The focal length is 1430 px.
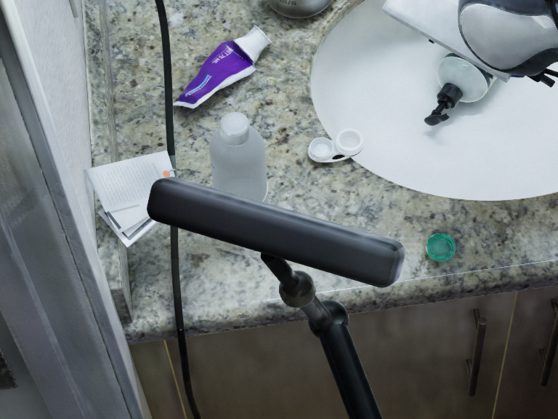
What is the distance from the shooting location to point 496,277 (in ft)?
4.950

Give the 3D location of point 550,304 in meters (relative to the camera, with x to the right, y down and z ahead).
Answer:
(0.312, 0.109, 1.643)

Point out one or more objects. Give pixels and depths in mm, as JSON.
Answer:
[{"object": "green round cap", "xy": [435, 249], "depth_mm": 1526}]

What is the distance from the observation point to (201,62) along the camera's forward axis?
1.673 m

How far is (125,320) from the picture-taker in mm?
1495

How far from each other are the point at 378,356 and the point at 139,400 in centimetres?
31.1

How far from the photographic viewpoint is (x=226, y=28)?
169.7 centimetres

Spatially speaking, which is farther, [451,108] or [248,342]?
[451,108]

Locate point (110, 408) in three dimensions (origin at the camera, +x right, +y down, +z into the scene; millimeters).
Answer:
(-182, 214, 1538)

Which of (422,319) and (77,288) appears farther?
(422,319)

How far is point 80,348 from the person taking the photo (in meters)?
1.409

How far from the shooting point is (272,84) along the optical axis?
1.651 metres

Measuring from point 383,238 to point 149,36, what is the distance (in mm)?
833

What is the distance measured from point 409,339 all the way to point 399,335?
0.060 ft

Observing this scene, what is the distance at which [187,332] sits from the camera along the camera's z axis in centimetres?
151.1

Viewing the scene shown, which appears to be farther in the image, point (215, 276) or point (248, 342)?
point (248, 342)

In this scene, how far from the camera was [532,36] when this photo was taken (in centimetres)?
113.7

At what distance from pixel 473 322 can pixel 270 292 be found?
0.280 metres
